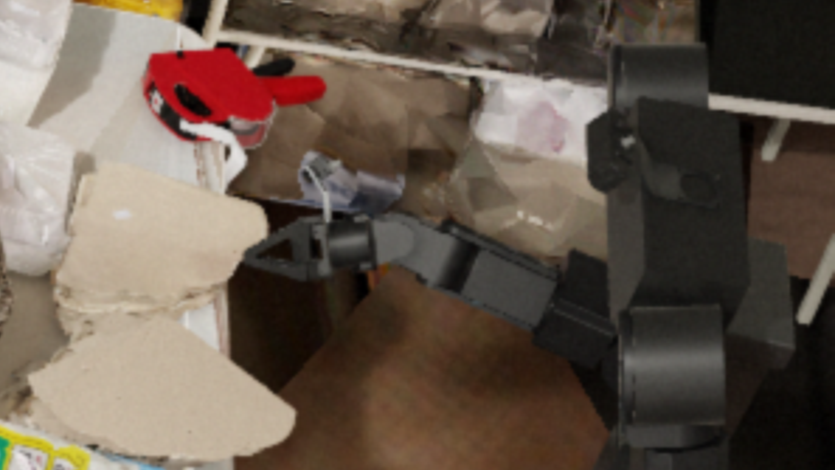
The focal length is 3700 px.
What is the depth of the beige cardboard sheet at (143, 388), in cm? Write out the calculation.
True size ≈ 20.1 cm
Edges: (94, 351), (230, 455)
Size in the image = √((230 - 94)² + (455 - 351)²) = 171 px
Depth = focal length · true size / size in the image = 3700 · 20.1 / 171 = 434.9 cm
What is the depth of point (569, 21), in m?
5.417
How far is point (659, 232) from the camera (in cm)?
380.9
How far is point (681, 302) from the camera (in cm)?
378.6
